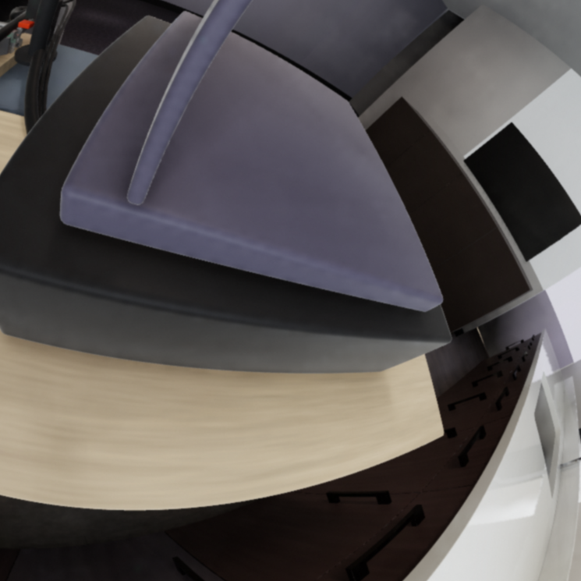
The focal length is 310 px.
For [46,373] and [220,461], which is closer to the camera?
[46,373]

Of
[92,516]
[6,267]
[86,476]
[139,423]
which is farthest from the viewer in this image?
[92,516]

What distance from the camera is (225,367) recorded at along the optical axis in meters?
0.253

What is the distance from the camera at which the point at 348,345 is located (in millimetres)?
240

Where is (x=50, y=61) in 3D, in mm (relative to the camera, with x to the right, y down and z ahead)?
(-354, -321, 253)

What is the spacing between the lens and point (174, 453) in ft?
0.675

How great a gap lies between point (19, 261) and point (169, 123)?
0.309 feet

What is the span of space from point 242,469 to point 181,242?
201 millimetres

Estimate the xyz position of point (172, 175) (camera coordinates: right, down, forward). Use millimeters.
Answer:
(-58, -55, 134)

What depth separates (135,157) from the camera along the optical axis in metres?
0.124

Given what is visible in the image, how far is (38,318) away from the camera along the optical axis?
0.448ft

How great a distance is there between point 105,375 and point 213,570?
1.844 feet

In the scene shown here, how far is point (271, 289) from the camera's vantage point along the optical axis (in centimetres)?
18.5

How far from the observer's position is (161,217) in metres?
0.122

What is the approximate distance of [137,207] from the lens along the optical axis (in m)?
0.116

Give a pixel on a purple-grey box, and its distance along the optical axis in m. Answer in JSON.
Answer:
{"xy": [206, 104], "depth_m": 0.180}

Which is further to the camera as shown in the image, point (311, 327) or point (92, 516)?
point (92, 516)

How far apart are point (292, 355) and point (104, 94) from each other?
10.00 inches
